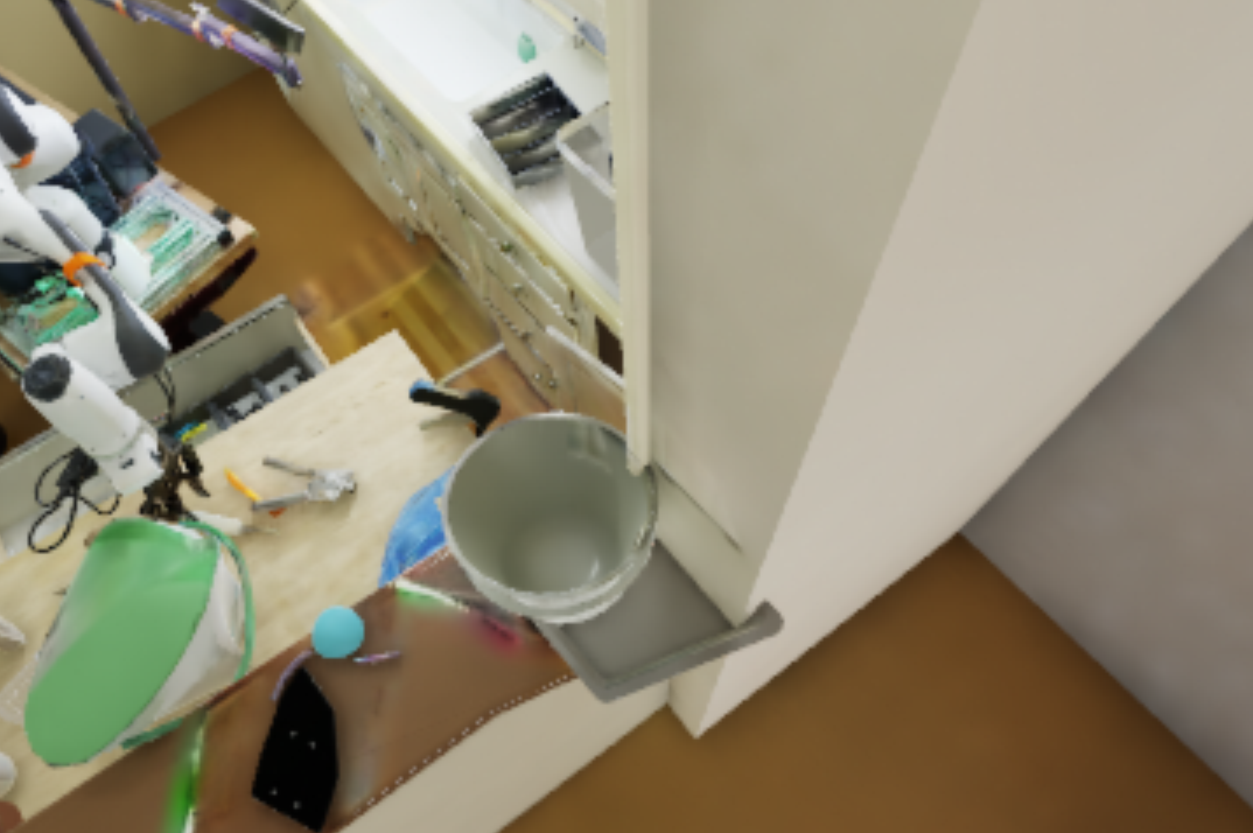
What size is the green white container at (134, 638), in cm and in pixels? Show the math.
Actual size ≈ 31.8 cm
Edge pixels: (140, 518), (140, 742)
Size in pixels = 742 - 518 = 224 px
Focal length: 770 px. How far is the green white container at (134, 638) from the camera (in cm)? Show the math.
Distance = focal length × actual size / size in pixels = 770 × 31.8 / 224 = 109.3 cm
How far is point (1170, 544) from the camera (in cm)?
158.7
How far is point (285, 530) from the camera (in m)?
1.361
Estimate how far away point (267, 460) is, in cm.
138.0
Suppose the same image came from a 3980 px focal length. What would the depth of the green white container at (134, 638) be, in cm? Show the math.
Distance = focal length × actual size / size in pixels = 3980 × 31.8 / 224 = 565.0 cm
